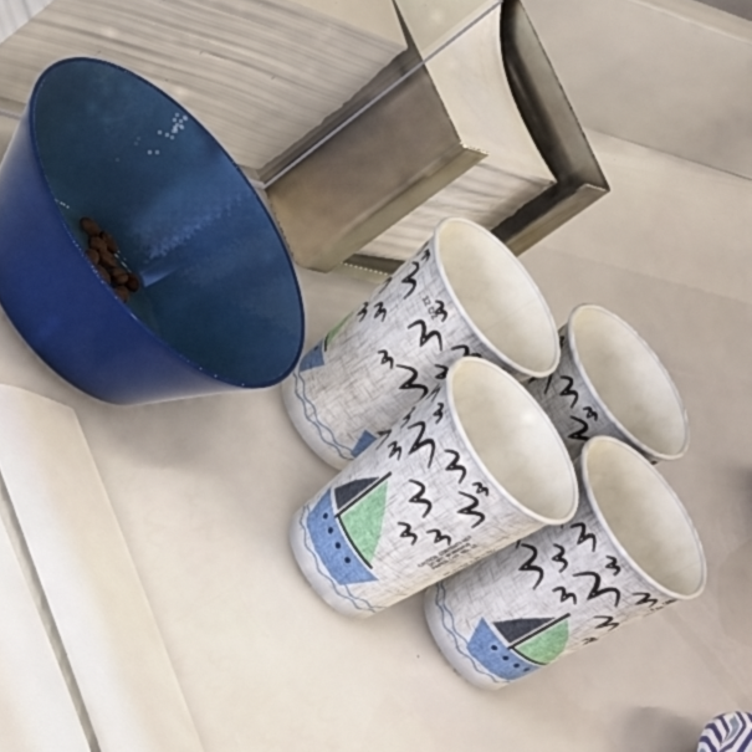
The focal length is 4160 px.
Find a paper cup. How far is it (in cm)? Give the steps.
Pixel: (506, 480)
Opposite edges: (335, 609), (543, 410)
Apparent size = sqrt((543 - 335)**2 + (609 - 410)**2) = 288 px
Actual size ~ 13.3 cm
Depth = focal length * actual size / apparent size = 4160 * 13.3 / 288 = 192.1 cm
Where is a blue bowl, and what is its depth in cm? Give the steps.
Pixel: (223, 341)
Opposite edges: (28, 99), (223, 392)
Apparent size = sqrt((223 - 28)**2 + (392 - 99)**2) = 352 px
Actual size ~ 15.5 cm
Depth = focal length * actual size / apparent size = 4160 * 15.5 / 352 = 183.2 cm
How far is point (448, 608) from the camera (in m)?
1.972
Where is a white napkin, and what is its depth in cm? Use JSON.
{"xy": [40, 602], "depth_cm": 174.2}
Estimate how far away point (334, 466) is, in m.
1.997
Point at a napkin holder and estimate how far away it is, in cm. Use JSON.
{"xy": [352, 180], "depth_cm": 207.3}
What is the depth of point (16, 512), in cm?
175.8
